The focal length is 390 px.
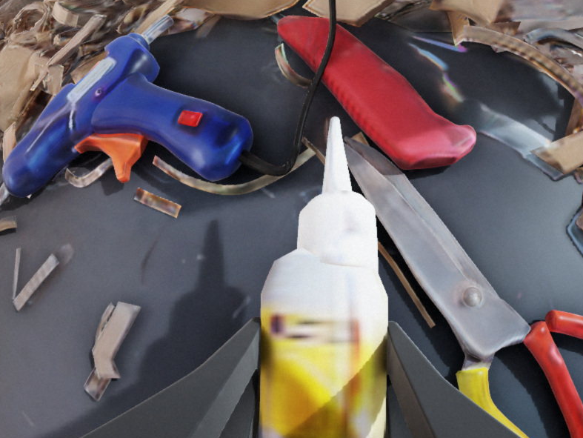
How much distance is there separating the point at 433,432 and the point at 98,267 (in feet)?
0.52

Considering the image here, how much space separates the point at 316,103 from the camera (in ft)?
0.63

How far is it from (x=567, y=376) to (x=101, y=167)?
0.23 metres

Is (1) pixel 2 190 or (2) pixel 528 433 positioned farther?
(1) pixel 2 190

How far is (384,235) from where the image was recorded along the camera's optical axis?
16.5 centimetres

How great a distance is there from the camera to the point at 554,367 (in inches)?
4.96

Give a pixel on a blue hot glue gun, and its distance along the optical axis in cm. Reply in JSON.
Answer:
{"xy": [117, 95], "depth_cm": 17.0}

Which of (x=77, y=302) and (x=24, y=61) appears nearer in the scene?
(x=77, y=302)

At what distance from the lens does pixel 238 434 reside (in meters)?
0.09

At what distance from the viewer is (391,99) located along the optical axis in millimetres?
172

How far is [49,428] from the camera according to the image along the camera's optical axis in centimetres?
13.7

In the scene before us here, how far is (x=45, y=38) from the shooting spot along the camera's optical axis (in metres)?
0.22

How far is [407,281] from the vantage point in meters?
0.15

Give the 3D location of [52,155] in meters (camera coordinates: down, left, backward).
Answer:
(-0.030, 0.120, -0.169)

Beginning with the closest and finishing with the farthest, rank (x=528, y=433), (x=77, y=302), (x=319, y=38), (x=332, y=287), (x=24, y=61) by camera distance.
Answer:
1. (x=332, y=287)
2. (x=528, y=433)
3. (x=77, y=302)
4. (x=319, y=38)
5. (x=24, y=61)

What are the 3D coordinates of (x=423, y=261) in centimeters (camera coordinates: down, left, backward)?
(1.8, -5.3, -15.1)

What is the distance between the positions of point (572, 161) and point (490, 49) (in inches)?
3.58

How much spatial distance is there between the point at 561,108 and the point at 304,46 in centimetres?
15.7
